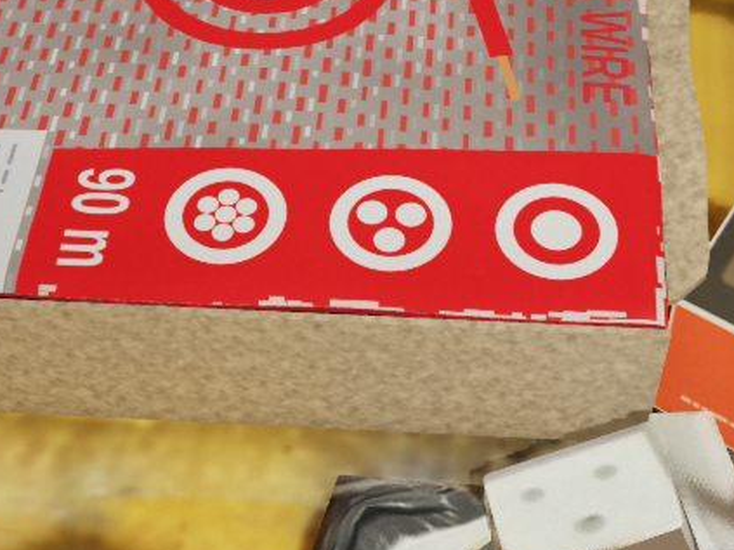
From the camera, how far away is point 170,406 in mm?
393

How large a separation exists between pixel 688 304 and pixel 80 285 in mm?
156

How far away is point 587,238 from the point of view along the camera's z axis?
368 millimetres

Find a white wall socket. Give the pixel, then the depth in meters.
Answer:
(707, 533), 0.336 meters

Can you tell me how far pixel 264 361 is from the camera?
1.222 ft

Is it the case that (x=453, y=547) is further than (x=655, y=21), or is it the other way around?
(x=655, y=21)

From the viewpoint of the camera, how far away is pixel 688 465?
34.8 cm

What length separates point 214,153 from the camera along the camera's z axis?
0.388 m

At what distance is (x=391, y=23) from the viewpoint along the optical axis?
41.9cm

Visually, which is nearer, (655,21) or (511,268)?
(511,268)

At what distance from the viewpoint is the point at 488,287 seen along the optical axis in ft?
1.178

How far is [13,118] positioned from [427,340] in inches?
5.35

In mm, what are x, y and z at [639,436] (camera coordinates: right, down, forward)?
(68, 41, 352)

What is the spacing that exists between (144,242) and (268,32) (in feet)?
0.276

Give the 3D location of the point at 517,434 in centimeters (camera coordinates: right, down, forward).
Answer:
(4.2, 4.5, 39.2)

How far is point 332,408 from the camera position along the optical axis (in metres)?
0.388

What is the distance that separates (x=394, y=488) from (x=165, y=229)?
9.1 centimetres

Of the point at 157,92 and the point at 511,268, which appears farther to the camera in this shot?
the point at 157,92
